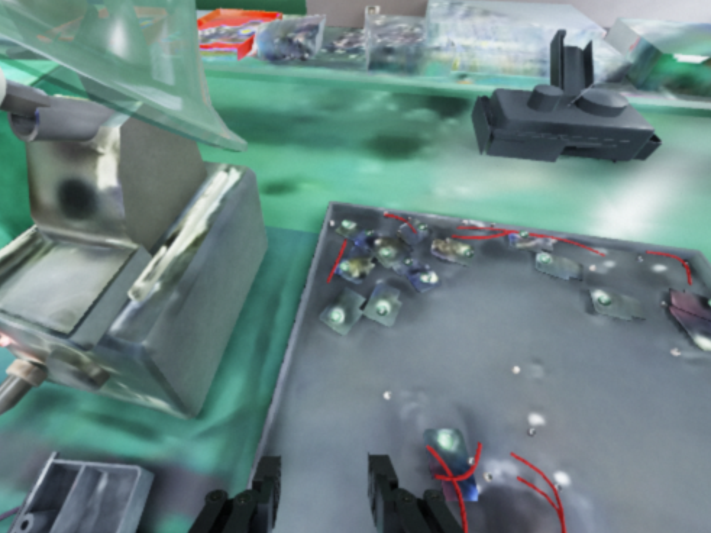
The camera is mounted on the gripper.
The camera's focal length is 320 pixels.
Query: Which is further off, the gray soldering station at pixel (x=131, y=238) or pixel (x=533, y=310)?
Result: pixel (x=533, y=310)
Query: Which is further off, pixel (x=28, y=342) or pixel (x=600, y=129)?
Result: pixel (x=600, y=129)
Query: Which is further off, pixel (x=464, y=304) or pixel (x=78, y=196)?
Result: pixel (x=464, y=304)
